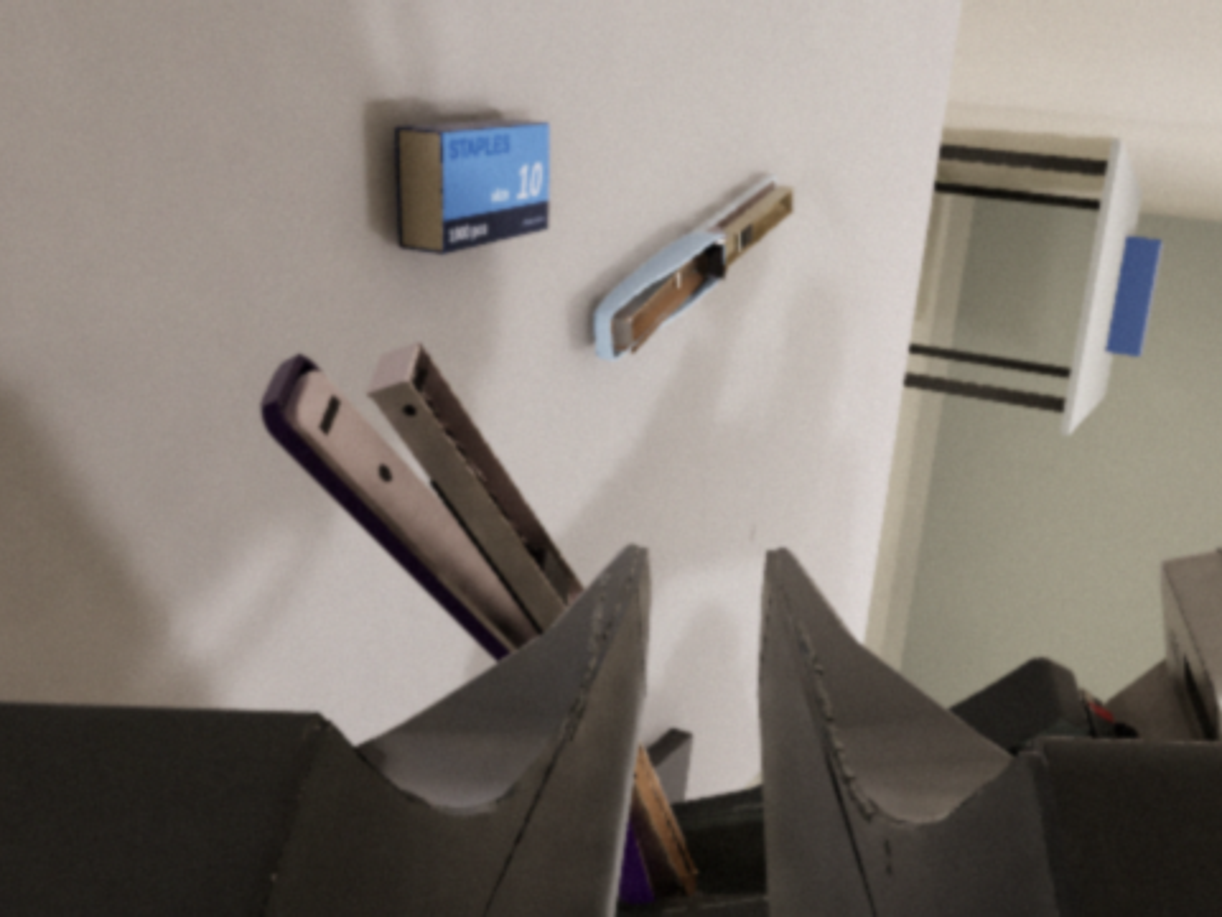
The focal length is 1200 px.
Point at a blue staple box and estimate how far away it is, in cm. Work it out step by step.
Pixel: (444, 205)
Edge pixels: (471, 122), (475, 246)
Apparent span = √((475 - 471)² + (246 - 122)²) = 124 px
Actual span ≈ 3.0 cm
Distance from the camera = focal length × actual span / apparent span = 1200 × 3.0 / 124 = 29.0 cm
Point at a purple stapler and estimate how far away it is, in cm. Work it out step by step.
Pixel: (520, 582)
Edge pixels: (374, 537), (480, 430)
Apparent span = √((480 - 374)² + (537 - 430)²) = 151 px
Actual span ≈ 2.5 cm
Distance from the camera = focal length × actual span / apparent span = 1200 × 2.5 / 151 = 19.9 cm
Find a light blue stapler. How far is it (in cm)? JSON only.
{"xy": [622, 314], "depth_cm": 38.9}
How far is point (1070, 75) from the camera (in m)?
1.795
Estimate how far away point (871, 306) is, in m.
0.745
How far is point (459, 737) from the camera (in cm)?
8.5
